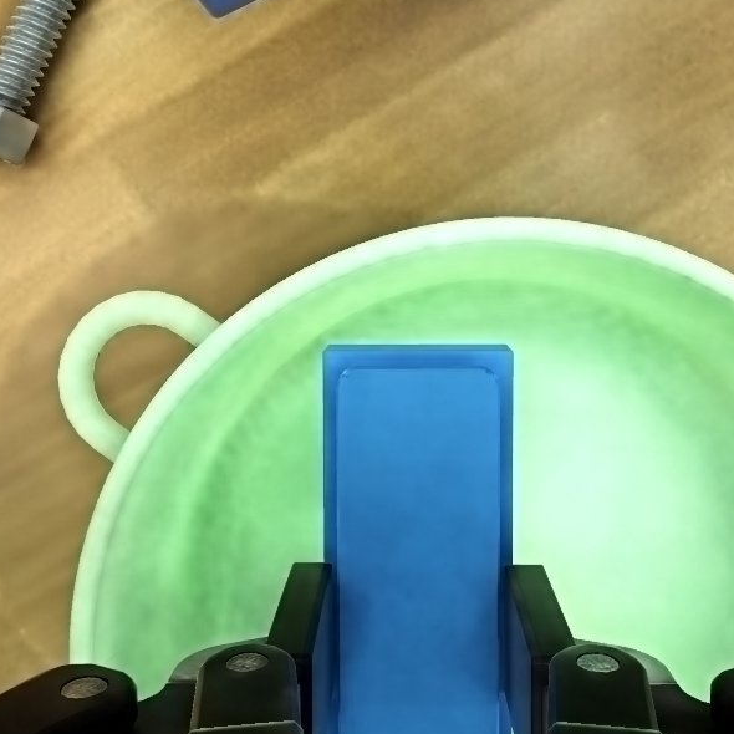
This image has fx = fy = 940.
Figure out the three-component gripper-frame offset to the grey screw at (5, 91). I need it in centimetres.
left by 9.0 cm / up by 9.8 cm / forward by 4.9 cm
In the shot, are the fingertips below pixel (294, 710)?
no
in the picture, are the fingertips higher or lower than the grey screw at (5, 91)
lower
